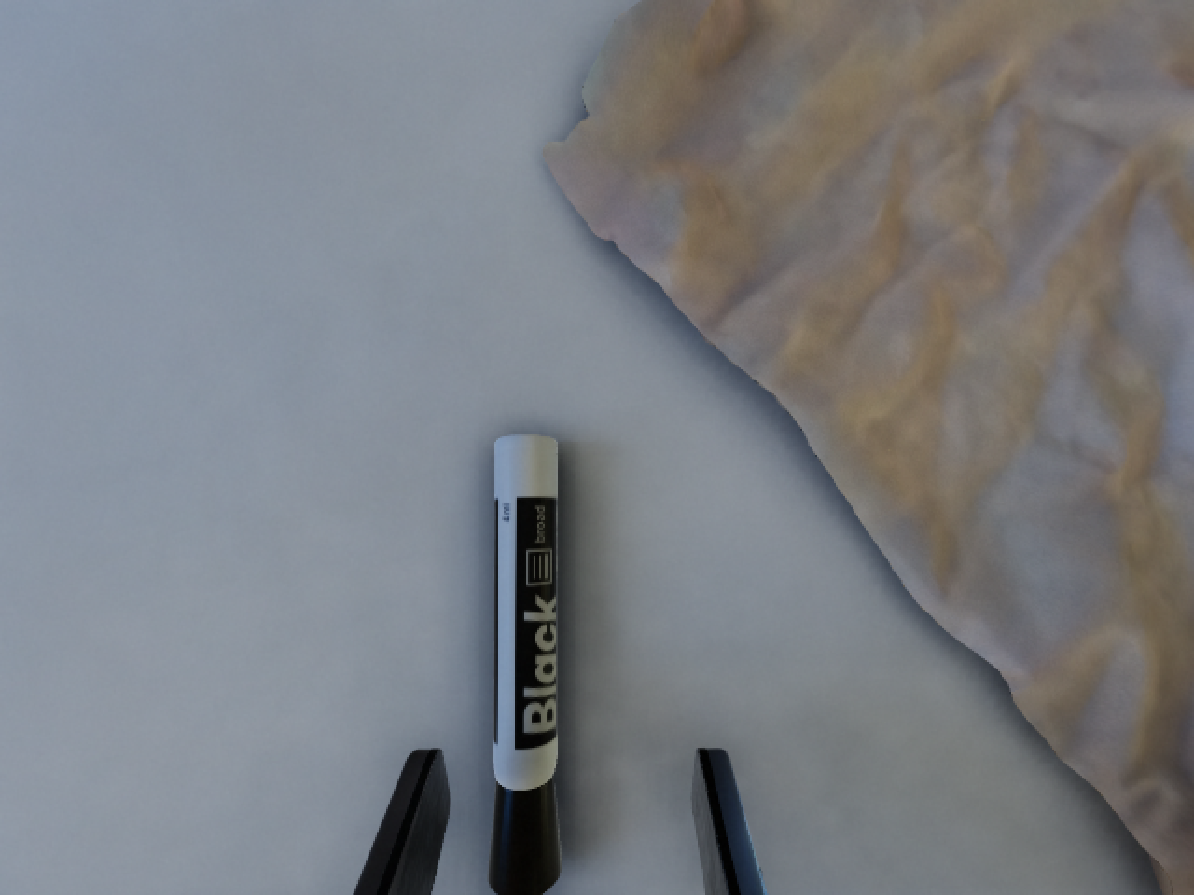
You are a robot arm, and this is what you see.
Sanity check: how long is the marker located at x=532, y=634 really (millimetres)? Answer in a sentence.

The longest measurement of the marker located at x=532, y=634 is around 91 millimetres.

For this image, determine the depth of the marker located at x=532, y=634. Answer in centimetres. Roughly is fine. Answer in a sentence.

The marker located at x=532, y=634 lies at roughly 12 centimetres from the camera.

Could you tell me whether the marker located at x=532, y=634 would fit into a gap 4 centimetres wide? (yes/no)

yes

